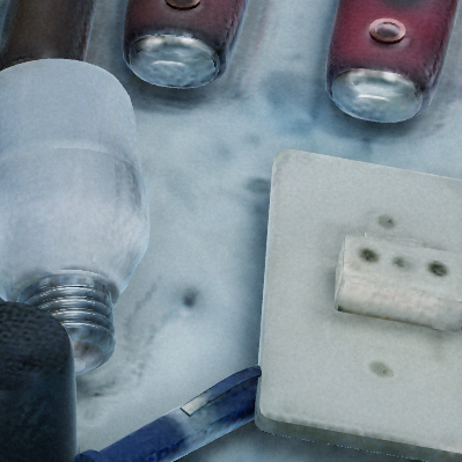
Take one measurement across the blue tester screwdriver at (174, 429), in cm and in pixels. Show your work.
True size ≈ 1.2 cm
Edges: (166, 413), (187, 453)
Size in the image = sqrt((187 - 166)^2 + (453 - 413)^2) = 45 px
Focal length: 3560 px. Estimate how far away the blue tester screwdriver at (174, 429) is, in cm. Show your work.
Depth = focal length * true size / size in the image = 3560 * 1.2 / 45 = 94.9 cm
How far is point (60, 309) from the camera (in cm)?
93.5
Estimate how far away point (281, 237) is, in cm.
97.4
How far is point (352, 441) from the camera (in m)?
0.92
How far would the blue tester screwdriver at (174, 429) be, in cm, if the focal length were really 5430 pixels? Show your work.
Depth = focal length * true size / size in the image = 5430 * 1.2 / 45 = 144.8 cm
